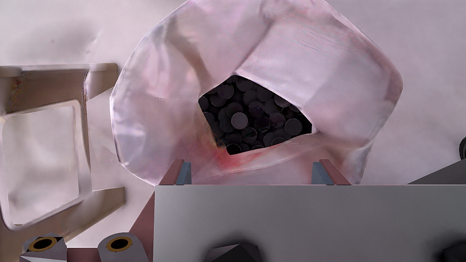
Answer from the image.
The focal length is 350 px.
What move in the plane at right angles to the fingers makes the tool tip face the spot at pixel (176,50) head-on?
0.074 m left, 0.036 m up
Tell me the end-effector-frame translation to the spot at pixel (328,53).
0.094 m right, 0.035 m up, 0.241 m forward
I want to point straight at the spot at pixel (288,180). In my camera view, up or down?
down
Need the left-right offset of the spot at pixel (288,180) wrt the fingertips.
0.070 m right
Compute the distance along the gripper's forward axis from the finger tips to the spot at pixel (288,180).
0.304 m
How much distance separates the camera from the spot at pixel (176,50)?
0.410 m
